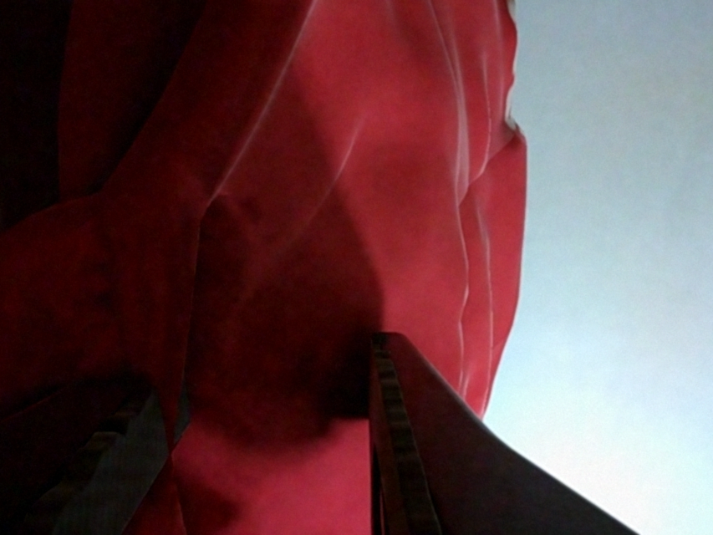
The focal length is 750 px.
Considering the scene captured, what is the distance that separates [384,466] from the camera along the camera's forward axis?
2.52 inches

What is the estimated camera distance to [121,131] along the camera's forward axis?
70 millimetres

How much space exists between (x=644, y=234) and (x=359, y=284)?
430 mm

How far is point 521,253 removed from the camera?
0.572 ft

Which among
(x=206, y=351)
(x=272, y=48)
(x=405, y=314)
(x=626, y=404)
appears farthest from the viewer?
(x=626, y=404)

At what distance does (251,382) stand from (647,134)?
411mm

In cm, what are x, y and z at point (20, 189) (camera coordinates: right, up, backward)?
(-5.2, 1.2, -11.6)

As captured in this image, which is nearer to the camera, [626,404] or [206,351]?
[206,351]

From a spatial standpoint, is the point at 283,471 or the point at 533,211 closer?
the point at 283,471

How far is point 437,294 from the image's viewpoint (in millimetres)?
104

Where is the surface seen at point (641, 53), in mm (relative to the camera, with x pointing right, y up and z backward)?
(155, 116, -412)

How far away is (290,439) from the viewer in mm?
86

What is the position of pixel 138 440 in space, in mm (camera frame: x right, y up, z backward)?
(-16, -13, -56)

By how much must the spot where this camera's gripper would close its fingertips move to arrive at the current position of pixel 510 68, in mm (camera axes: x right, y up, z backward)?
(41, 56, -64)

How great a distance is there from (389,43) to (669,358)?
0.501 metres

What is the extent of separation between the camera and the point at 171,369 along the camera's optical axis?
62mm

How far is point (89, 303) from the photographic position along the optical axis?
5.9 centimetres

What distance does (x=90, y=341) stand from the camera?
0.060 m

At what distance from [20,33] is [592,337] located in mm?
494

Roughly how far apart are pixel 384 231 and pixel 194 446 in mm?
33

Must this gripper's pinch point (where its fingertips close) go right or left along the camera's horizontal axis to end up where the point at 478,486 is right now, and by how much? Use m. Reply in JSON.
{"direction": "right", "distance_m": 0.017}

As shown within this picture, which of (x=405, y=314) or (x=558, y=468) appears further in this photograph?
(x=558, y=468)

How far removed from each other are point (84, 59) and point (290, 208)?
23mm

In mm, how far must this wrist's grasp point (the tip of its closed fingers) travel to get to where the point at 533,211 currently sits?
427

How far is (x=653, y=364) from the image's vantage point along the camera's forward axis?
1.767 ft

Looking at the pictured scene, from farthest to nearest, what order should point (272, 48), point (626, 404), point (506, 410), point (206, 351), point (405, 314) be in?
point (506, 410) > point (626, 404) > point (405, 314) > point (206, 351) > point (272, 48)

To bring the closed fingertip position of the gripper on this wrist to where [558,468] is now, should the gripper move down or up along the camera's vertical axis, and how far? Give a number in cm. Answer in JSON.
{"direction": "down", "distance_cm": 15.7}
